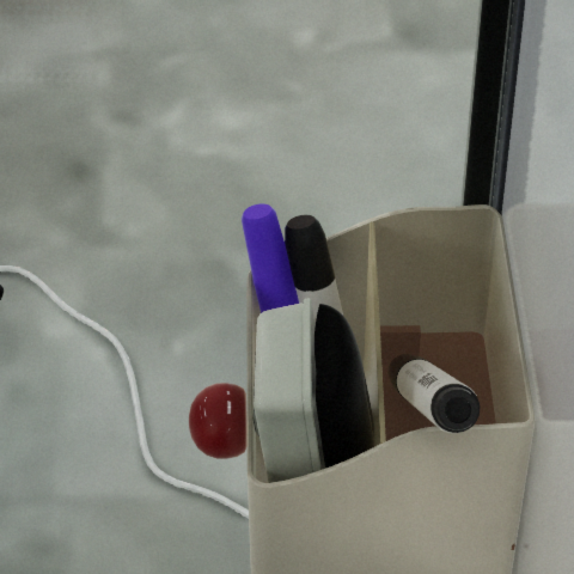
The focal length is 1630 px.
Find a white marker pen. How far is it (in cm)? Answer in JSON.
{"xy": [440, 401], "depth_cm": 54.4}
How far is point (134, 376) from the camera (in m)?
1.900
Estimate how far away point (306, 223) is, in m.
0.652
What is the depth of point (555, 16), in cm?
52.6
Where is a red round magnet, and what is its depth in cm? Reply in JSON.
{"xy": [224, 402], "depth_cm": 64.4}
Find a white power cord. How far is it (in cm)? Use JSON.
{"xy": [41, 284], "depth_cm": 199.7}
